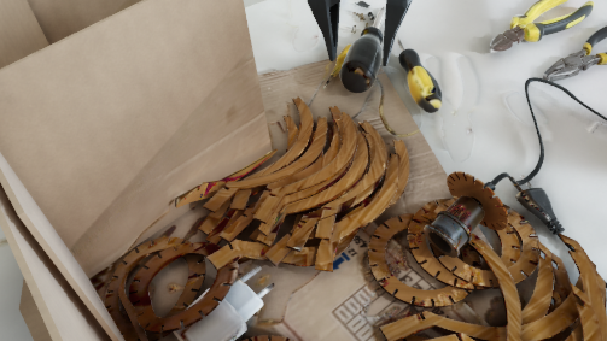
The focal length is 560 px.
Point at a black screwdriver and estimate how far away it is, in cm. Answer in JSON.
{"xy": [366, 50], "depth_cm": 60.0}
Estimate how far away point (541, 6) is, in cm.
67.3
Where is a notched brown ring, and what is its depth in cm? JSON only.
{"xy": [149, 317], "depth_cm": 40.9}
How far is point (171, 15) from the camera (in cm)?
39.2
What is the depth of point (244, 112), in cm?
49.3
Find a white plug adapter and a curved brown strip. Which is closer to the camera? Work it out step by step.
White plug adapter: pixel (234, 307), depth ≈ 41.1 cm
Curved brown strip: pixel (241, 186), depth ≈ 50.7 cm
Depths: 41.1 < 50.7
Closer: white plug adapter
